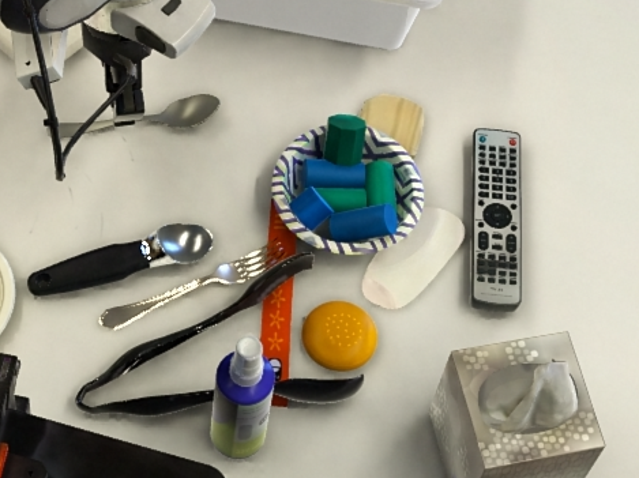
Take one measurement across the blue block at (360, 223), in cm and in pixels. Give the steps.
Physical size ~ 6.6 cm
Endpoints: (329, 230), (396, 217)
Size in pixels = sqrt((396 - 329)**2 + (230 - 217)**2) = 68 px
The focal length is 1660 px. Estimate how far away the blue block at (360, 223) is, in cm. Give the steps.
Depth = focal length * physical size / size in pixels = 1660 * 6.6 / 68 = 161.1 cm
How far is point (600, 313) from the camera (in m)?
1.64
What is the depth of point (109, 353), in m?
1.57
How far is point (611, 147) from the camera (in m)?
1.73
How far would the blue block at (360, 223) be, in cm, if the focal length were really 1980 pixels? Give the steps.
Depth = focal length * physical size / size in pixels = 1980 * 6.6 / 68 = 192.2 cm
